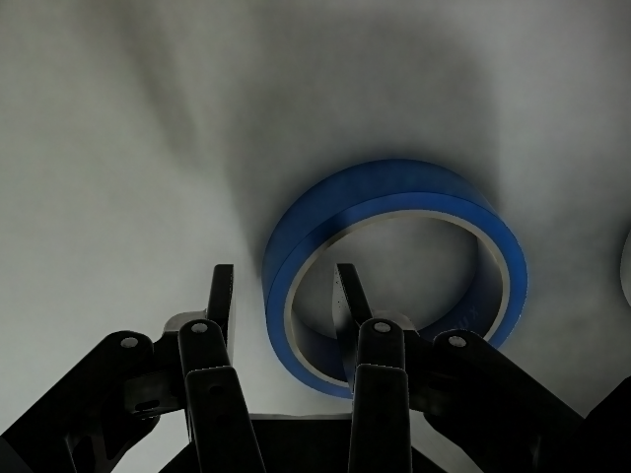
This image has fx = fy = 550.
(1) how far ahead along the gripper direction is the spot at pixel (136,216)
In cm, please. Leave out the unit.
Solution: 1.7
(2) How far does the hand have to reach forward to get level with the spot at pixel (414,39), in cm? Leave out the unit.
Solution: 1.3
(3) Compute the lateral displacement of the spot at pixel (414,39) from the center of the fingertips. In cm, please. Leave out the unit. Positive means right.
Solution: 4.0
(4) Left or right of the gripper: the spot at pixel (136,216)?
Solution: left
